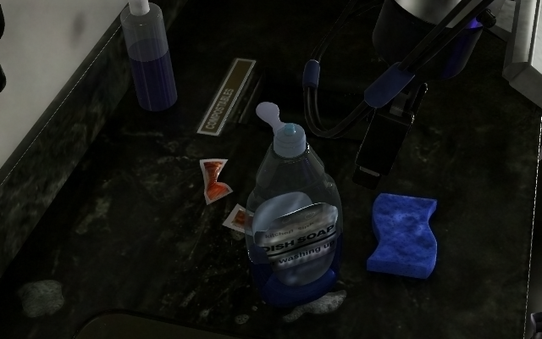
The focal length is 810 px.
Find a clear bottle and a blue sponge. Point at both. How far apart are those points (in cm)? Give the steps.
Clear bottle: at (154, 45), depth ~ 110.0 cm
Blue sponge: at (410, 235), depth ~ 94.5 cm
Gap across the image ~ 40.4 cm
Depth gap = 110.0 - 94.5 = 15.5 cm
Total distance = sqrt(gap across the image**2 + depth gap**2) = sqrt(40.4**2 + 15.5**2) = 43.3 cm
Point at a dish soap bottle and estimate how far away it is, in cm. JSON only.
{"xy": [304, 218], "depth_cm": 82.3}
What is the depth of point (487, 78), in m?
1.19
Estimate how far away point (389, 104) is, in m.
0.60
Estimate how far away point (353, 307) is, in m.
0.90
